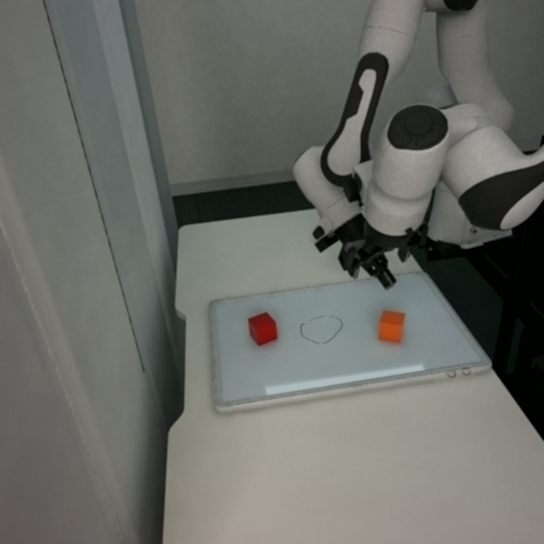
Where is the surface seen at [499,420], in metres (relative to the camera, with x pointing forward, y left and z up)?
(1.022, -0.432, -0.282)

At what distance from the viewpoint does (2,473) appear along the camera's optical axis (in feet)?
1.524

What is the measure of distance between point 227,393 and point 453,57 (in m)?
0.890

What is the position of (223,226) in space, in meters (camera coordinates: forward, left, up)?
(1.816, 0.165, 0.154)

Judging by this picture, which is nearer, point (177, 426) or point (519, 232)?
point (177, 426)

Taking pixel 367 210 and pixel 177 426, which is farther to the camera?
pixel 177 426

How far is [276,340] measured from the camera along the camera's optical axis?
4.118 feet

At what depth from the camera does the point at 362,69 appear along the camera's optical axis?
1.034m

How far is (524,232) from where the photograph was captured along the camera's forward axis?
3.795ft

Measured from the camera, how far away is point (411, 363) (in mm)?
1153

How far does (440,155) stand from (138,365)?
0.736 meters

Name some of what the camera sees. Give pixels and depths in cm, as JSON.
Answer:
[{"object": "orange cube", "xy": [395, 325], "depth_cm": 118.9}, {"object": "whiteboard", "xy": [320, 356], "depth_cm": 119.5}, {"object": "red cube", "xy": [261, 333], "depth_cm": 122.5}]

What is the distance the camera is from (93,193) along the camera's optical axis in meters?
0.909

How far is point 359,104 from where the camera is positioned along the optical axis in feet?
3.398

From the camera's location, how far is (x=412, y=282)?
141.5 centimetres

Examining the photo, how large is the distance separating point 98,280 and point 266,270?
734 millimetres

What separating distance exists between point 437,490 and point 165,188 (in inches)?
57.65

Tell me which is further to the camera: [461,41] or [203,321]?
[203,321]
